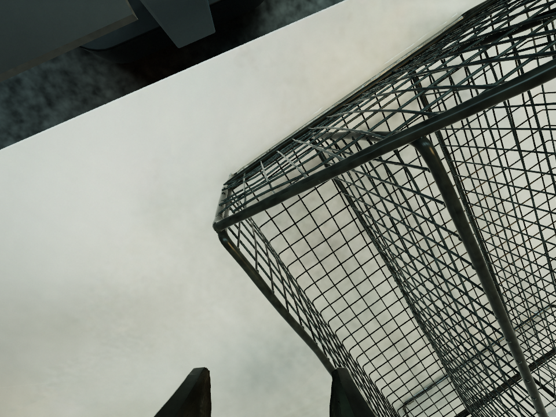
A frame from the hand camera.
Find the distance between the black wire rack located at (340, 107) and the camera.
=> ~169 millimetres
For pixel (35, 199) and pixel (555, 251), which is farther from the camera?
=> pixel (555, 251)
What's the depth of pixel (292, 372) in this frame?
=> ~288 millimetres
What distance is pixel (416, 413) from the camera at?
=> ~340 millimetres
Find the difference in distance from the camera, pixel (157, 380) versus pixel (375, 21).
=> ~69 millimetres
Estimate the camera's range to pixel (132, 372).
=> ~260 millimetres
